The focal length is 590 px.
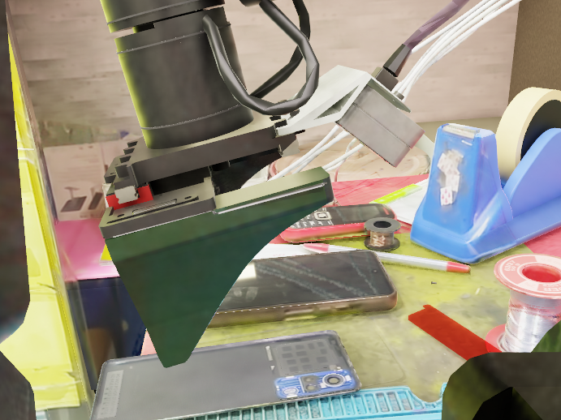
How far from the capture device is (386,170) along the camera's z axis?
82.0cm

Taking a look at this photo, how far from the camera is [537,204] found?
541 mm

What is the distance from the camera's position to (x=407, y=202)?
1.974 ft

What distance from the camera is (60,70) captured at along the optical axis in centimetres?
92.4

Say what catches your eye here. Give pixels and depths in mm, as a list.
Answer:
- black phone (296, 293): 429 mm
- solder spool (550, 286): 340 mm
- thin white rod (390, 259): 487 mm
- flat red strip (456, 341): 384 mm
- blue desktop tape dispenser (532, 199): 531 mm
- phone back cover (179, 392): 347 mm

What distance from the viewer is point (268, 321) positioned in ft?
1.365

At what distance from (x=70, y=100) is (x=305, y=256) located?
2.016 feet

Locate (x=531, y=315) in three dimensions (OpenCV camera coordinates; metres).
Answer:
(0.149, 0.063, 0.352)

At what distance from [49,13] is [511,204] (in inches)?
28.34

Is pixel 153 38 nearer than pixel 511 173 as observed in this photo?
Yes

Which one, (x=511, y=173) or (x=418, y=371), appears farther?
(x=511, y=173)

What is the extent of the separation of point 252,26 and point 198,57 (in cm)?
68.0

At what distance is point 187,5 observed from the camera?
268 millimetres

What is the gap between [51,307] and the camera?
0.795 m

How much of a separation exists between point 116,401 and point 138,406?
0.015 metres

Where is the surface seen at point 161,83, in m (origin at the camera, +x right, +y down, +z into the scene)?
(-0.054, -0.058, 0.275)

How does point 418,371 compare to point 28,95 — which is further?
point 28,95

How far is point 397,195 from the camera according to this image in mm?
610
